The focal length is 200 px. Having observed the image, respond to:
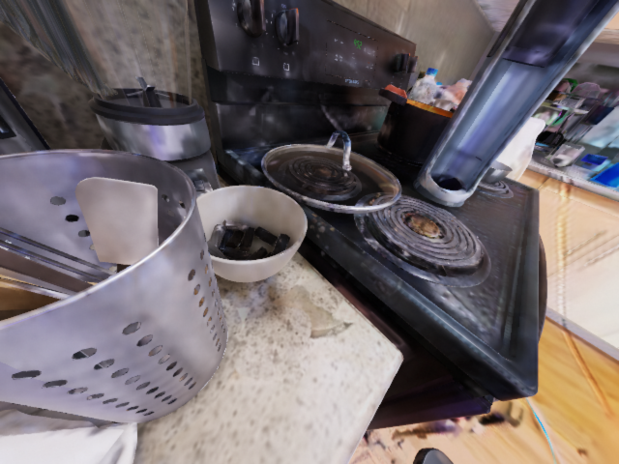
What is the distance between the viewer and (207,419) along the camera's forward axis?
0.173m

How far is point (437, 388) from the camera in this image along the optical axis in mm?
254

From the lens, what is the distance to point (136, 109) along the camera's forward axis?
239 millimetres

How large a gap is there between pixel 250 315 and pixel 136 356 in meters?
0.154

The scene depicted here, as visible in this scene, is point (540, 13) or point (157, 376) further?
point (540, 13)

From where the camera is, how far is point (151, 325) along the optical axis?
0.094m

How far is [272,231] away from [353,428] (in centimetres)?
26.2

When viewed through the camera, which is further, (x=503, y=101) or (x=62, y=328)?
(x=503, y=101)

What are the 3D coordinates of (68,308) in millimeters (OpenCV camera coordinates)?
(-77, 25, 63)

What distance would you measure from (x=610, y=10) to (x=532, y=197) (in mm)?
424

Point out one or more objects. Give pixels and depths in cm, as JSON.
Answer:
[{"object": "spatula", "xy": [126, 221], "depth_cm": 8.7}, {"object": "glass pot lid", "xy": [321, 168], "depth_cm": 36.2}, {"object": "white bowl", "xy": [255, 207], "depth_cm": 32.9}, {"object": "tall blue-grey appliance", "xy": [497, 85], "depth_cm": 38.5}]

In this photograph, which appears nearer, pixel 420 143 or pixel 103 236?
pixel 103 236

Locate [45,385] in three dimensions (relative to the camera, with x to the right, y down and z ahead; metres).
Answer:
(-0.176, 0.103, 0.132)

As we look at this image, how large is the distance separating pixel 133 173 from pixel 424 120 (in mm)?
635

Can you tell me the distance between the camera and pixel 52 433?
131mm

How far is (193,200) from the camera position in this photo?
105 millimetres

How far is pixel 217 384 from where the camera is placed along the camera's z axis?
19.1 cm

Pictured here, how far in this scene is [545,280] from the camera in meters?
0.401
